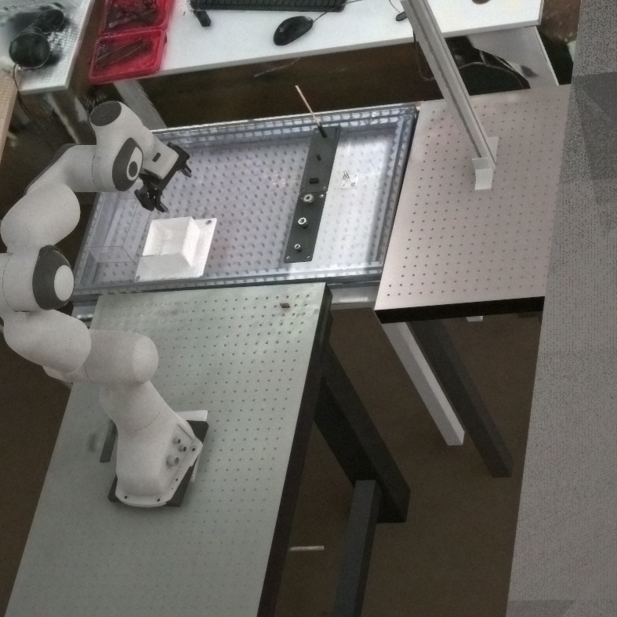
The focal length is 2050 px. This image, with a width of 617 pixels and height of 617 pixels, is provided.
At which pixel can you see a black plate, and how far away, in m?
(326, 144), 4.816 m

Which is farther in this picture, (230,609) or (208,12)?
(208,12)

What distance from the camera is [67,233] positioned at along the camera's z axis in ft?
12.96

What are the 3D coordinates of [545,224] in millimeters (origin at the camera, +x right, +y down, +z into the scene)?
(513, -182, 4446)

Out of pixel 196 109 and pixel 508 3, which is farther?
pixel 196 109

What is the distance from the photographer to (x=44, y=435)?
5.64 metres

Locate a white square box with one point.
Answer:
(182, 237)

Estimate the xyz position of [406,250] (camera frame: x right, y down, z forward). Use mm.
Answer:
(217, -129, 4540)

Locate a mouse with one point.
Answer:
(288,28)

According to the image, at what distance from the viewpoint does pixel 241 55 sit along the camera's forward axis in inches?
204.84

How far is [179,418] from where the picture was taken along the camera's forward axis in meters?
4.34

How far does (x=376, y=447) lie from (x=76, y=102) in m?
1.32

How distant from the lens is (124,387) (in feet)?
13.50

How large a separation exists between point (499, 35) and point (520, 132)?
0.46 m

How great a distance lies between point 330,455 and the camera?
17.238 feet

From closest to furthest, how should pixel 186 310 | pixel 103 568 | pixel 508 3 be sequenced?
pixel 103 568 < pixel 186 310 < pixel 508 3

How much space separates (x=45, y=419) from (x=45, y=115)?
0.85m

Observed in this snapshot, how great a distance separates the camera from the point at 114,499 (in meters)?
4.35

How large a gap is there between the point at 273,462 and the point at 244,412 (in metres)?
0.16

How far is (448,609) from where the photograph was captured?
4861mm

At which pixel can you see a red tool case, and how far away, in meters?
[122,16], 5.454 meters
